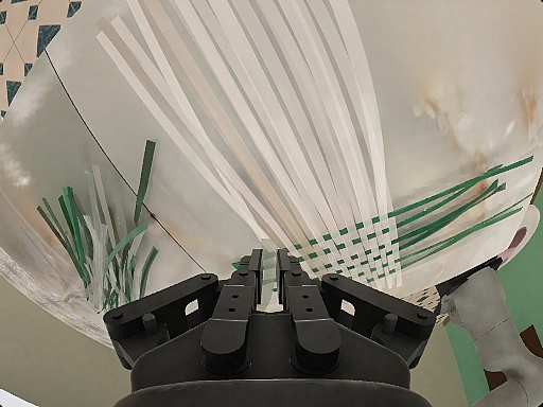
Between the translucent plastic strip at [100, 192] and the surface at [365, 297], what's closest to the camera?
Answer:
the surface at [365, 297]
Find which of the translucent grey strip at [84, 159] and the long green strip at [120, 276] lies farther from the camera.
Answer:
the long green strip
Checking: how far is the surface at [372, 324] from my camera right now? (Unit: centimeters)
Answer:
8.1 centimeters
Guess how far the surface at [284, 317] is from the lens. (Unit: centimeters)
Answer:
7.8 centimeters
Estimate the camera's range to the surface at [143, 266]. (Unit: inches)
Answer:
11.7 inches
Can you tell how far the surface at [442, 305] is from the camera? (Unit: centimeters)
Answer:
44.7 centimeters
